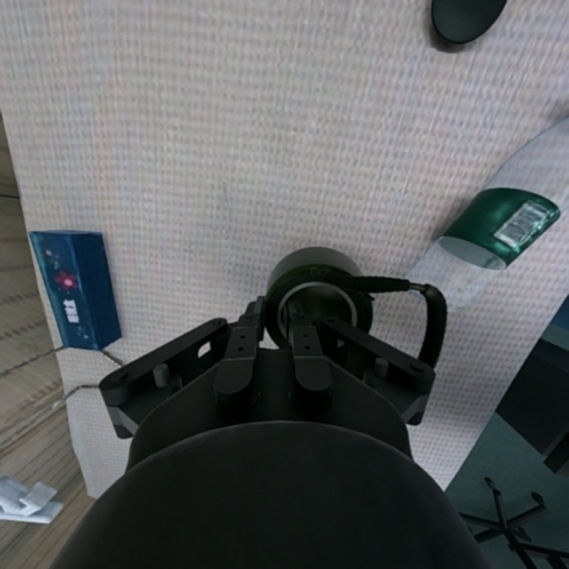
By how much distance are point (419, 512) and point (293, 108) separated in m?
0.283

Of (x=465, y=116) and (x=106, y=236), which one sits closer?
(x=465, y=116)

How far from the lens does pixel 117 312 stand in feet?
0.955

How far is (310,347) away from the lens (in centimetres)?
7.9

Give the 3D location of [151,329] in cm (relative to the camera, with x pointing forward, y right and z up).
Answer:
(29.5, -21.3, -7.2)

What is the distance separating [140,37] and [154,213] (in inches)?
6.90

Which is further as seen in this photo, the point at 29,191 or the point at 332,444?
the point at 29,191

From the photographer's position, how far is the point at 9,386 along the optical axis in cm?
33.5

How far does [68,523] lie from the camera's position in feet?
1.848

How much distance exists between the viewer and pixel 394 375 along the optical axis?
0.077 metres

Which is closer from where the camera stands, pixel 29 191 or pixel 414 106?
pixel 414 106

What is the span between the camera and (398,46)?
17.9 centimetres

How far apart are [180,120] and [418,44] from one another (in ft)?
0.840

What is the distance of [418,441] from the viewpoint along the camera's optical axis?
0.313m

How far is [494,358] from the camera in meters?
0.261

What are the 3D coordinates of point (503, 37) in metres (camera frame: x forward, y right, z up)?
(0.172, 0.205, 0.231)

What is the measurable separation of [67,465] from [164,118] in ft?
2.826
